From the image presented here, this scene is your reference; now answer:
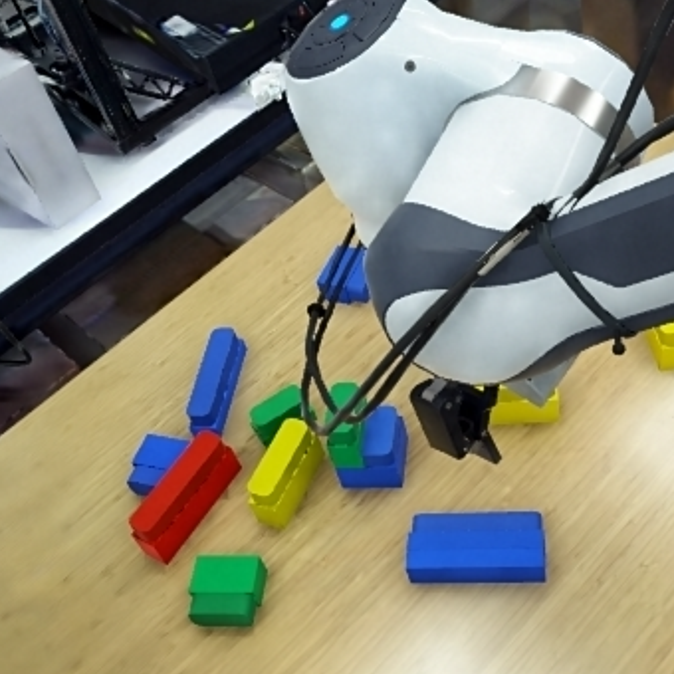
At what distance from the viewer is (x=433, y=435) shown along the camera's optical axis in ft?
2.183

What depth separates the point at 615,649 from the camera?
855 mm

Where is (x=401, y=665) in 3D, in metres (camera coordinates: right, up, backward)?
(0.058, -0.293, -0.890)

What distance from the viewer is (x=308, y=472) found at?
102.8 centimetres

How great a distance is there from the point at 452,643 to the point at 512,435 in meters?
0.230

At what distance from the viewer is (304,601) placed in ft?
3.121

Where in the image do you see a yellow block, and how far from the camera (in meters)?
(282, 498), 0.988 meters

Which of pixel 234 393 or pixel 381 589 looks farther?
pixel 234 393

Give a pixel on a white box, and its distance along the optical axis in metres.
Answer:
(6, 159), 1.227 metres

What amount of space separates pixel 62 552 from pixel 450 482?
40.6cm

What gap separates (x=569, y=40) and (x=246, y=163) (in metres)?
1.004

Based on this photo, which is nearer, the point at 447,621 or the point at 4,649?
the point at 447,621

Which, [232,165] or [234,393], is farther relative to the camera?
[232,165]

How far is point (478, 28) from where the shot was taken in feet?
1.555

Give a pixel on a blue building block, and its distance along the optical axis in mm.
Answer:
[528, 565], 889 mm

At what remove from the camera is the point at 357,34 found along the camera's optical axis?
470 millimetres

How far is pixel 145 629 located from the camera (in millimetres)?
970

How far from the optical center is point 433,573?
918 mm

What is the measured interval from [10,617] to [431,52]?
775mm

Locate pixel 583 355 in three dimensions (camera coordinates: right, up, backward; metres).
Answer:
(0.267, -0.020, -1.067)
